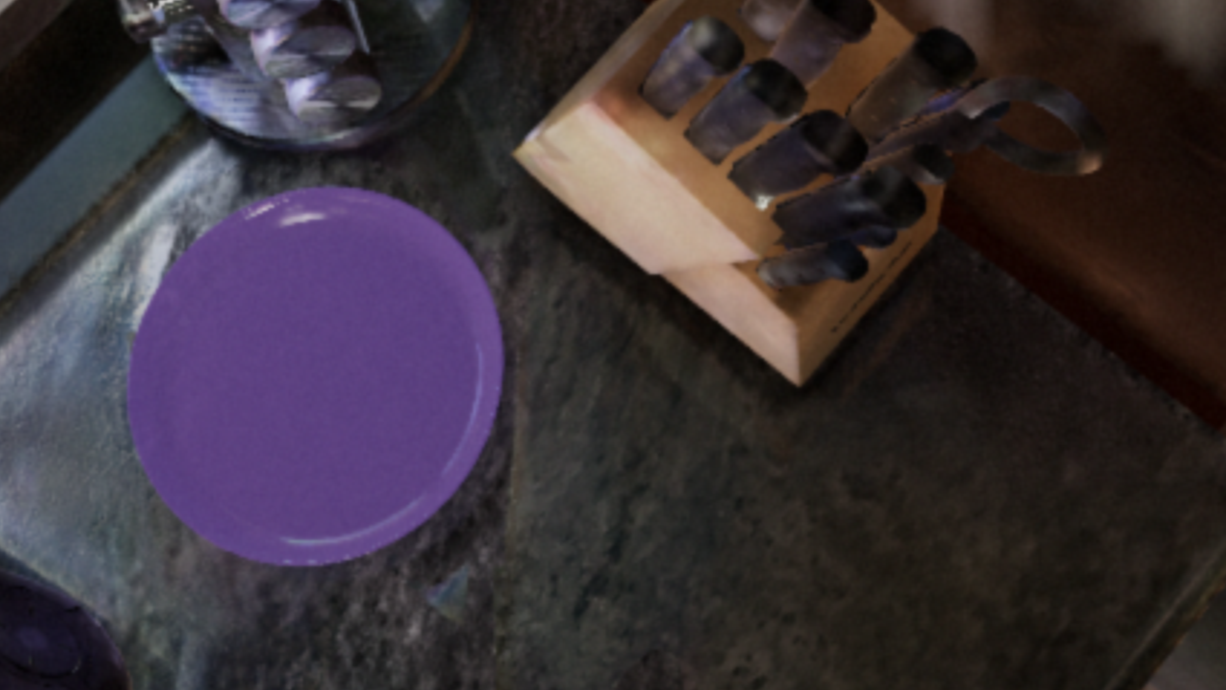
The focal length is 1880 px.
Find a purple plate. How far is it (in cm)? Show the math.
Position in the image: (338, 339)
Endpoints: (176, 516), (455, 237)
Size in the image = √((455 − 176)² + (516 − 237)²) = 395 px
Physical size ≈ 18.8 cm
Depth = focal length × physical size / size in the image = 1880 × 18.8 / 395 = 89.5 cm
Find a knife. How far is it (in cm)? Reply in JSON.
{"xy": [852, 215], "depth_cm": 63.3}
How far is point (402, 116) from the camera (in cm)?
96.4
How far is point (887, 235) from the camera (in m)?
0.68
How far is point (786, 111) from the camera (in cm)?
60.9
